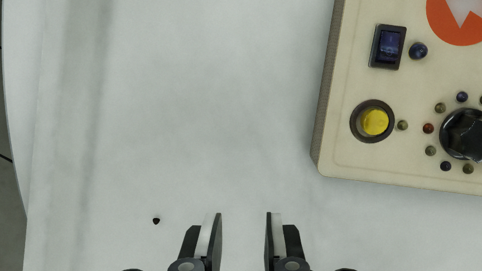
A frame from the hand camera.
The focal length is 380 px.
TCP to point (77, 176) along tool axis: 6.0cm.
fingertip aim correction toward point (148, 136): Left by 6.0cm, up by 2.5cm.
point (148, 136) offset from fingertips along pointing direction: 6.7cm.
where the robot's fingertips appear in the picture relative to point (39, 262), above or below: Above.
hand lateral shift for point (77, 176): Left by 10.3cm.
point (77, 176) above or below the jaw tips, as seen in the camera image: Above.
